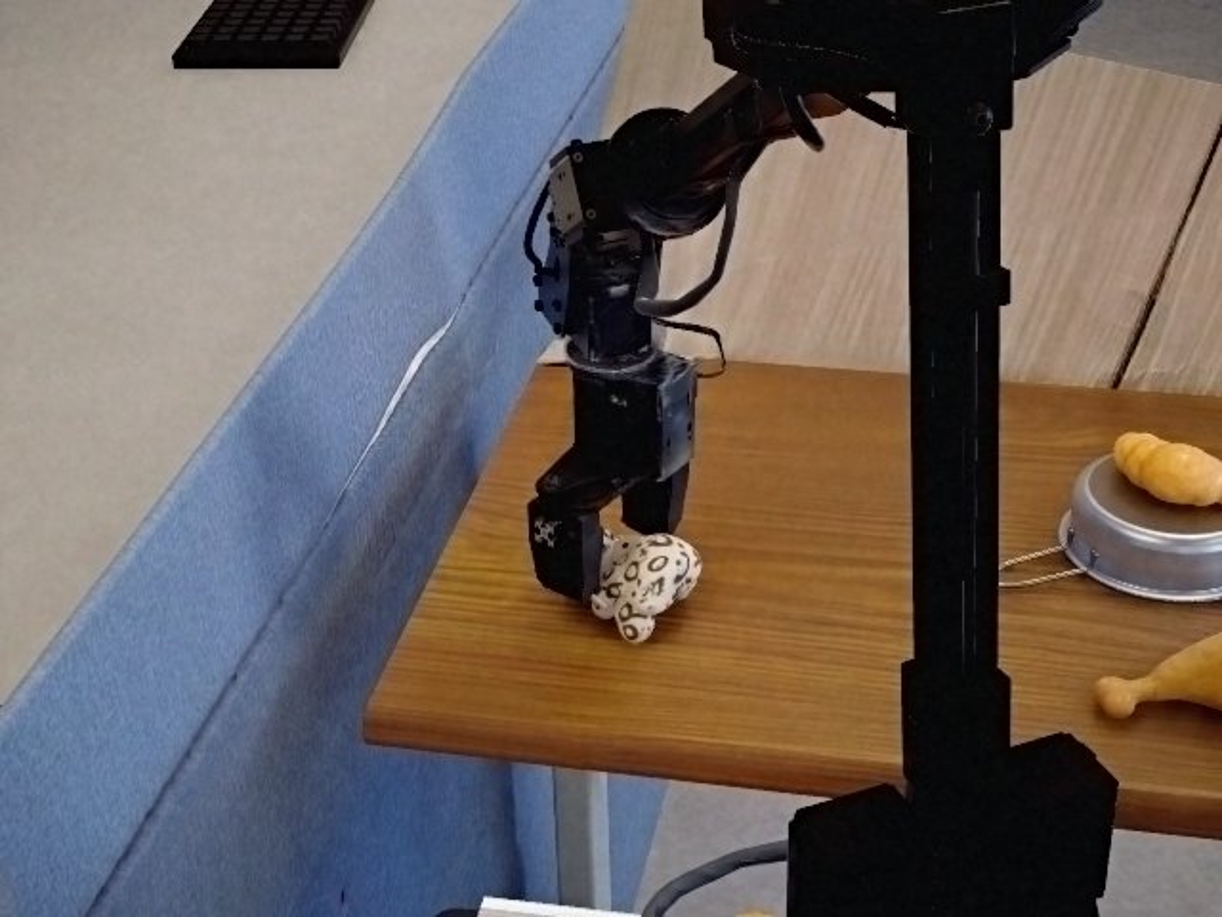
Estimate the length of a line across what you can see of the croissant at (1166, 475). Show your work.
Physical size ~ 2.7 cm
Opposite edges: (1160, 499), (1176, 443)
Apparent size = sqrt((1176 - 1160)**2 + (499 - 443)**2) = 58 px
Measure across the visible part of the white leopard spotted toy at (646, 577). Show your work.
Physical size ~ 4.9 cm
Opposite edges: (636, 643), (653, 534)
Apparent size = sqrt((653 - 636)**2 + (643 - 534)**2) = 110 px
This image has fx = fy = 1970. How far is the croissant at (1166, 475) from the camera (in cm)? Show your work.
Depth = focal length * physical size / apparent size = 1970 * 2.7 / 58 = 91.7 cm
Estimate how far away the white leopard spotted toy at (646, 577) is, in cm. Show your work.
Depth = focal length * physical size / apparent size = 1970 * 4.9 / 110 = 87.8 cm
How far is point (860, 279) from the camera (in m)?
1.08
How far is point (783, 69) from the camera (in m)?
0.54
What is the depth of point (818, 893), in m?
0.62
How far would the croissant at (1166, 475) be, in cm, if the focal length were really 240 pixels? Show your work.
Depth = focal length * physical size / apparent size = 240 * 2.7 / 58 = 11.2 cm
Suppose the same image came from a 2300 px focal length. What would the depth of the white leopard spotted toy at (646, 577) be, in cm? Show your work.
Depth = focal length * physical size / apparent size = 2300 * 4.9 / 110 = 102.5 cm
